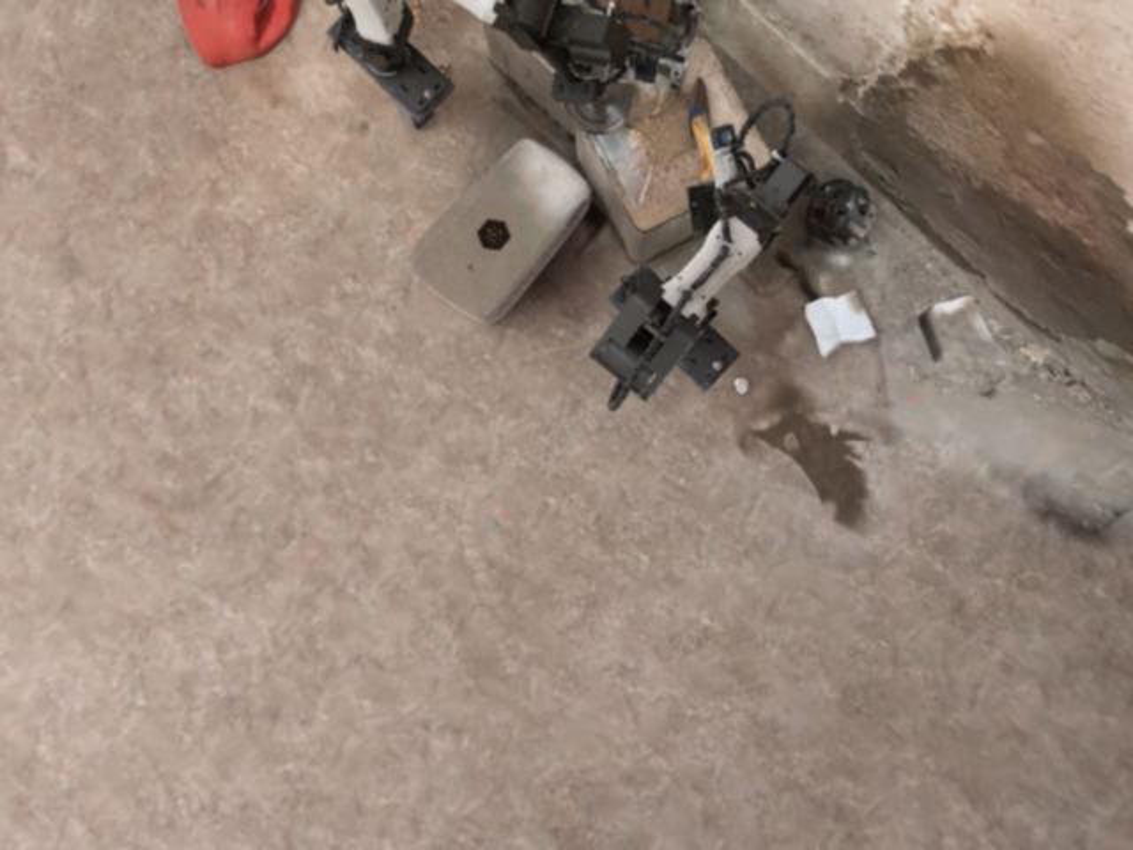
> Does a 0.3 ft opening suffice to grasp the rounded rectangular block at pixel (507, 206) across its width?
No.
> What's the camera depth reading for the rounded rectangular block at pixel (507, 206)? In feet, please. Reply in plain English.
Close to 6.0 ft.
> Report the depth value at the white paper scrap at pixel (832, 332). In feet, please. Reply in plain English.
I'd say 6.2 ft.
> What length does the rounded rectangular block at pixel (507, 206) have? In feet, please. Reply in plain English.
It comes to about 1.0 ft.
